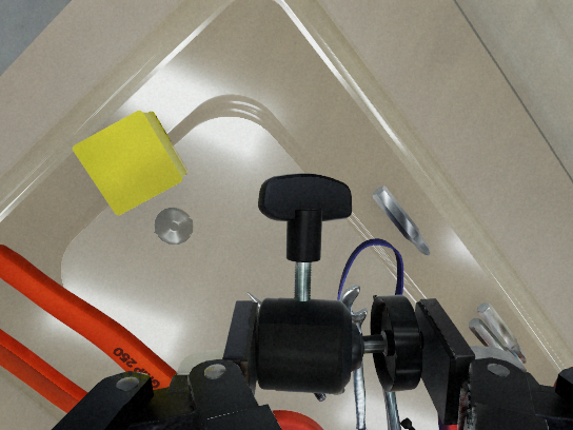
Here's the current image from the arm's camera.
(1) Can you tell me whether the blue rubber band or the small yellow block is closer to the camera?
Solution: the small yellow block
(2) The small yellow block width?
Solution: 3.4cm
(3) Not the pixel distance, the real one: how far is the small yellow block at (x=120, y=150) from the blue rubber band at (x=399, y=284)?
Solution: 13.1cm
